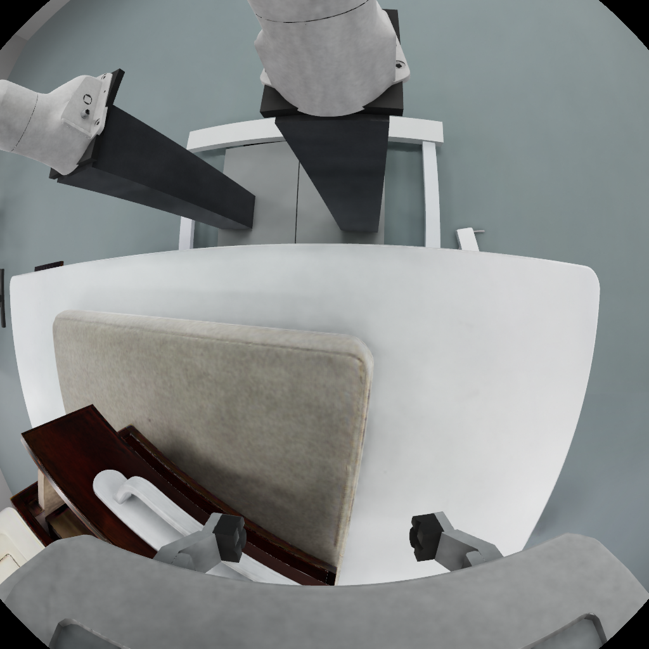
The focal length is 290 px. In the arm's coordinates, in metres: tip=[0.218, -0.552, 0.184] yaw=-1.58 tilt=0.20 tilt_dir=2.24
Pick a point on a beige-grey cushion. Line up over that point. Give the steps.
Beige-grey cushion: pixel (241, 424)
Going straight down, the gripper lands at: (353, 401)
Gap right in the picture: about -0.118 m
Gap up in the picture: about -0.037 m
Picture right, in the arm's axes = (cos(yaw), sin(yaw)) = (cos(-1.58), sin(-1.58)) = (-0.009, -1.000)
Picture up, in the arm's axes = (-sin(yaw), cos(yaw)) = (1.000, -0.009)
Move = gap right * picture right + gap up * picture up = -0.118 * (-0.009, -1.000) + (-0.037) * (1.000, -0.009) = (-0.036, 0.118) m
Target = tip + move = (0.218, -0.552) + (-0.036, 0.118) = (0.182, -0.434) m
Length of the move = sqrt((-0.036)^2 + 0.118^2) = 0.123 m
Lined up already (within 0.02 m)? 0.123 >= 0.02, so no
